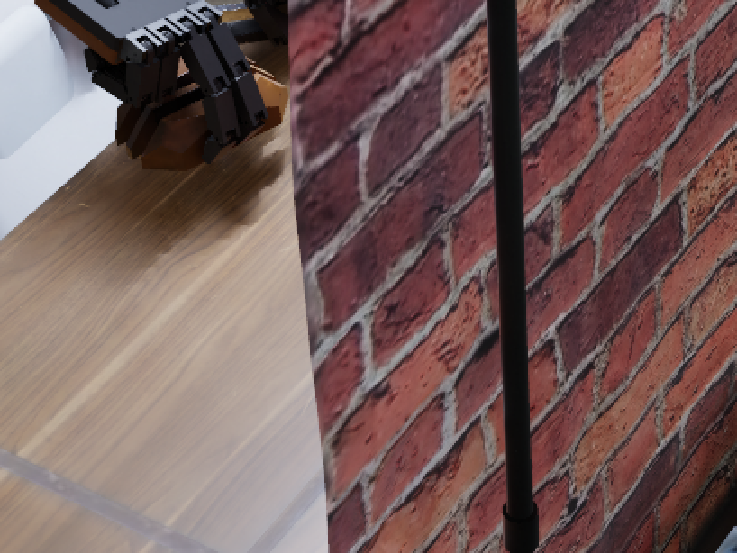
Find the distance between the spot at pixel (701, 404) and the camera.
about 2.13 m

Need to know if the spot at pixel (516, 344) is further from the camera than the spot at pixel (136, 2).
nope

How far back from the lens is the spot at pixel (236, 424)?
about 2.20 m

